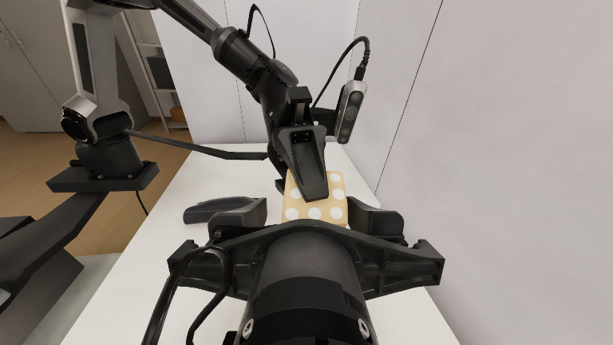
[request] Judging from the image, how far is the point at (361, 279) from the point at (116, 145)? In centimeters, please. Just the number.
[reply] 55.4
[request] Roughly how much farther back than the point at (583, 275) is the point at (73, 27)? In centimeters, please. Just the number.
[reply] 10.3
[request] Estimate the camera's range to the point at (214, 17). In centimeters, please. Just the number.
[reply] 54.6
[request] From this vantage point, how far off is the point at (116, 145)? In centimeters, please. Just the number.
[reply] 41.0
